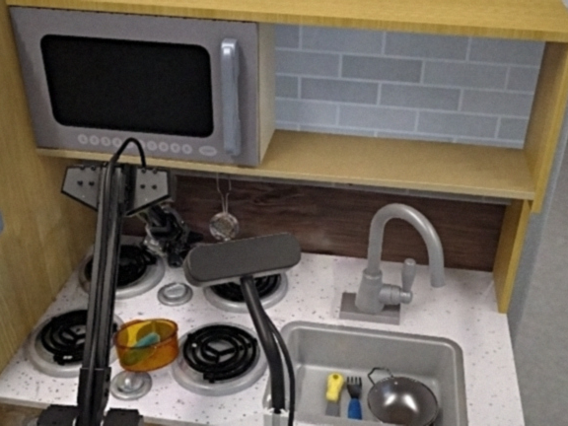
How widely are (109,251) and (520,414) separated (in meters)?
0.555

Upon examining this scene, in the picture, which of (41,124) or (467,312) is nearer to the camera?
(41,124)

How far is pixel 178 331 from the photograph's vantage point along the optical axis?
1.006 m

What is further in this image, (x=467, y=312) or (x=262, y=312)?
(x=467, y=312)

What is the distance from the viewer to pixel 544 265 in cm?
217.0

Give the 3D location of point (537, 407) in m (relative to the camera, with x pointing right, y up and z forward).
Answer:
(0.621, -0.477, 1.673)

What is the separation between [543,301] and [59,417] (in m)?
1.667

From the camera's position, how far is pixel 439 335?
1002mm

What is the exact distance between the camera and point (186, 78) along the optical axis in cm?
88.1

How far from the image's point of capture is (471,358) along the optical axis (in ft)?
3.158

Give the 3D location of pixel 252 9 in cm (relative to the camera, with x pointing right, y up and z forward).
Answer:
(-3.7, 24.1, 82.0)

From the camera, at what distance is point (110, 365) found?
94.8 centimetres

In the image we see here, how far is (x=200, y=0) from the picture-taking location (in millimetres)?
849

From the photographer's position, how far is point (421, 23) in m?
0.787

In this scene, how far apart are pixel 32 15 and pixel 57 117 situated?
0.140m

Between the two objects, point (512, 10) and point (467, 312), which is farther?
point (467, 312)

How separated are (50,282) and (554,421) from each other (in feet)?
4.017
